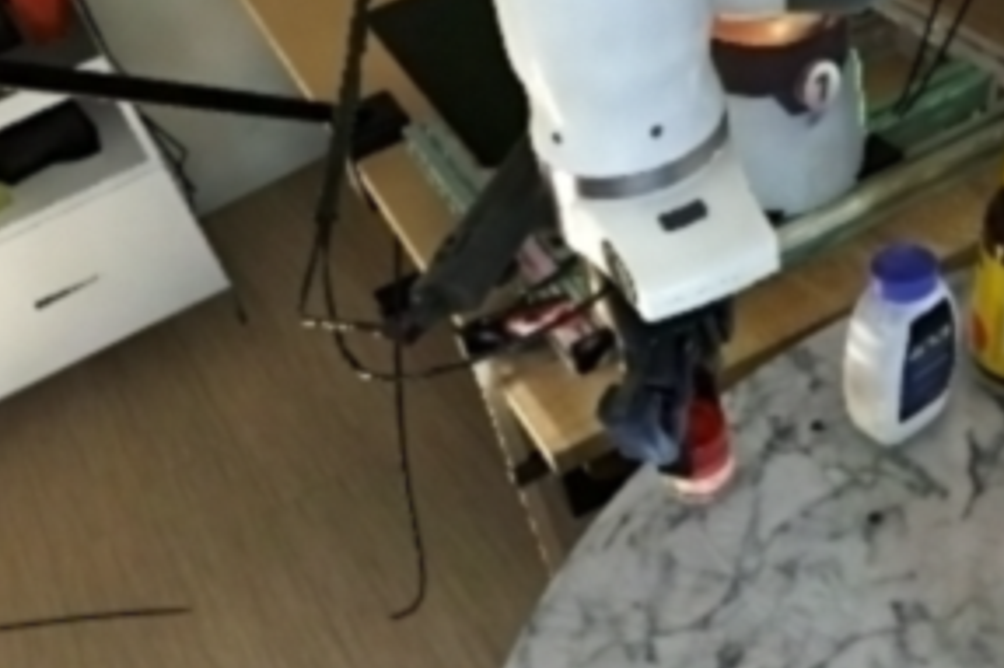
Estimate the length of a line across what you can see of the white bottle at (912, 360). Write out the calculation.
True size ~ 7.3 cm
Opposite edges: (843, 360), (954, 360)
Size in the image = 954 - 843 = 111 px
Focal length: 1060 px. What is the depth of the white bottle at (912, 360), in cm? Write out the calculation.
Depth = focal length * true size / size in the image = 1060 * 7.3 / 111 = 69.7 cm
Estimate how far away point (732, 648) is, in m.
0.650
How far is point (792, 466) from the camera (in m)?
0.732
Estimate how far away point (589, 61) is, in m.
0.411
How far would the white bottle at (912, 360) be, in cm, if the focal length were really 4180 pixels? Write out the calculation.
Depth = focal length * true size / size in the image = 4180 * 7.3 / 111 = 274.9 cm
